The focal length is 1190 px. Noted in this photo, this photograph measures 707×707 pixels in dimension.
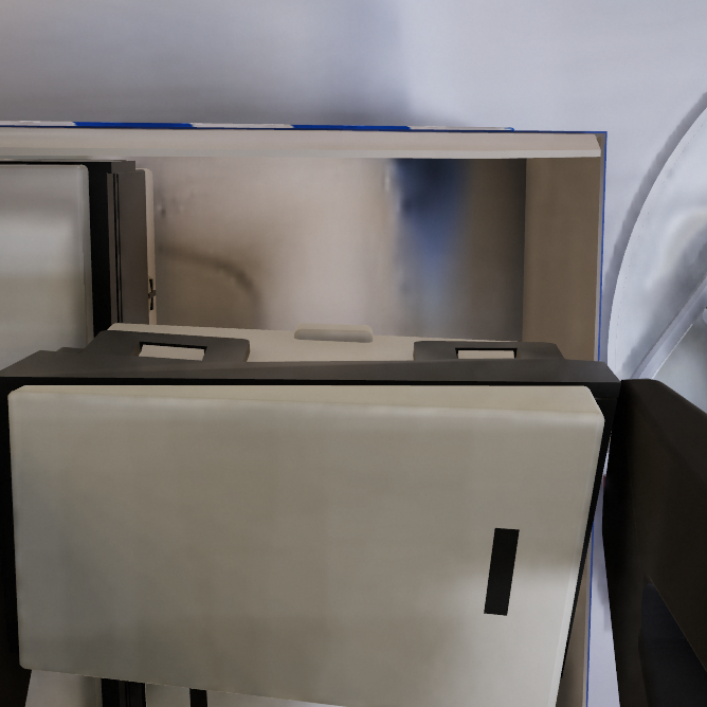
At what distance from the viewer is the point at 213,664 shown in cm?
7.7

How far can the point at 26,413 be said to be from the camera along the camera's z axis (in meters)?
0.075

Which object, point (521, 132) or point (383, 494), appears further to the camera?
point (521, 132)

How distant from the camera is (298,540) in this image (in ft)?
0.246

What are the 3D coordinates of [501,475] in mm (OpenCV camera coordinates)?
(9, 7, 73)

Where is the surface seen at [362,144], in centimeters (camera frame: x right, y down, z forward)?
(0.1, -1.4, 7.9)

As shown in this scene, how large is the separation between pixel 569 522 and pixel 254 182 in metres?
0.086

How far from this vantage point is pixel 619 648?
84 millimetres

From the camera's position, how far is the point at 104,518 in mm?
76

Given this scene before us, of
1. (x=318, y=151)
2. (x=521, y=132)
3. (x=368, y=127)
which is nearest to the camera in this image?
(x=318, y=151)

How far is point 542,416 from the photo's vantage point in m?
0.072

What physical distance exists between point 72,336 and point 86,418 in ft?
0.147

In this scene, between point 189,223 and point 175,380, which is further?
point 189,223

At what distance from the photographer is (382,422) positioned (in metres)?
0.073

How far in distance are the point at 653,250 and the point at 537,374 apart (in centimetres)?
10.9

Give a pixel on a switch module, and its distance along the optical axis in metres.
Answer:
(435, 457), 0.073 metres

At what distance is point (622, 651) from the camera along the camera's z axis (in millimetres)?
83

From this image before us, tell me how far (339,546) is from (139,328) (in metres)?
0.038
